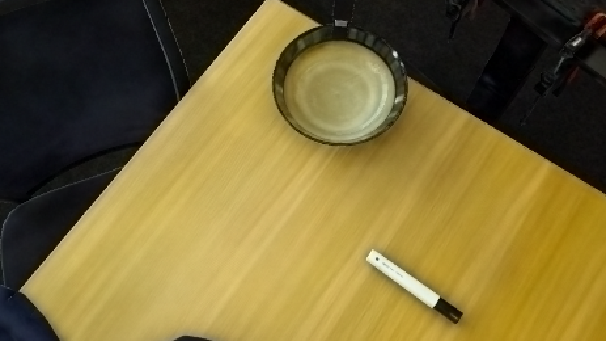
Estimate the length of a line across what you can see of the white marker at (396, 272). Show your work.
Physical span ≈ 10.7 cm
Edge pixels: (369, 253), (436, 302)
Span in pixels = √((436 − 369)² + (302 − 253)²) = 83 px
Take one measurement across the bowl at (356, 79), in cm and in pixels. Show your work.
Physical span ≈ 20.1 cm
Edge pixels: (272, 84), (408, 84)
Span in pixels = 408 − 272 = 136 px
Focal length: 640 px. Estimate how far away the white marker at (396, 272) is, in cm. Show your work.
Depth = focal length × physical span / span in pixels = 640 × 10.7 / 83 = 82.5 cm
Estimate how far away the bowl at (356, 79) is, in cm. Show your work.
Depth = focal length × physical span / span in pixels = 640 × 20.1 / 136 = 94.6 cm
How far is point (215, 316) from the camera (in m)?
0.89
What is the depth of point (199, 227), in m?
0.94
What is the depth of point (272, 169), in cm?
96.8
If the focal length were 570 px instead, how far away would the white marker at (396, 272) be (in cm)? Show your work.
Depth = focal length × physical span / span in pixels = 570 × 10.7 / 83 = 73.5 cm
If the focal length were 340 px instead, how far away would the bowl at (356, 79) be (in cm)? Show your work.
Depth = focal length × physical span / span in pixels = 340 × 20.1 / 136 = 50.3 cm
